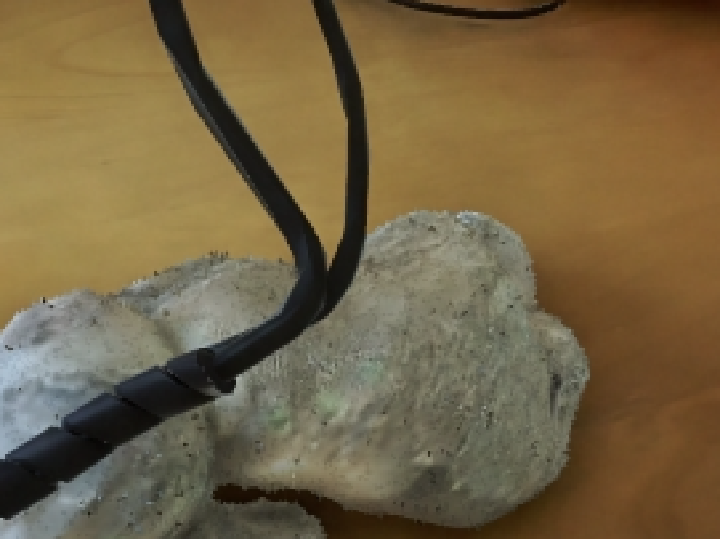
how about the point at (375, 444), is it farther than 20 inches from the camera
No.
What depth does the camera see the point at (73, 104) at? Round it.
20 inches.
How far do you reckon the point at (142, 157) is from the point at (142, 463)? Round it.
7 inches.
Less than 10 inches between the lens and the point at (142, 157)?
No.
